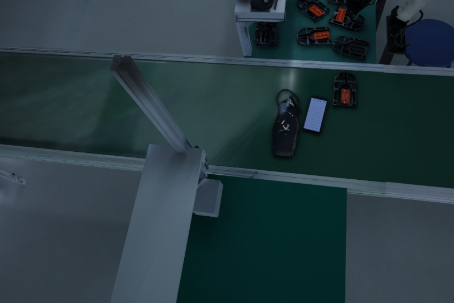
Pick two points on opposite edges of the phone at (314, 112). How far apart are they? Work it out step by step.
Physical size ≈ 17.1 cm
Opposite edges: (310, 132), (319, 96)
Size in the image = √((319 − 310)² + (132 − 96)²) = 37 px
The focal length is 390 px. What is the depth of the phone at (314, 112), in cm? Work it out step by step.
Depth = focal length × physical size ÷ size in the image = 390 × 17.1 ÷ 37 = 180.2 cm
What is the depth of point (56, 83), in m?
1.976
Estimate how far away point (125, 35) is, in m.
3.141
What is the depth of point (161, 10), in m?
3.211
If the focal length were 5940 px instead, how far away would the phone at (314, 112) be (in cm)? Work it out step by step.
Depth = focal length × physical size ÷ size in the image = 5940 × 17.1 ÷ 37 = 2745.2 cm
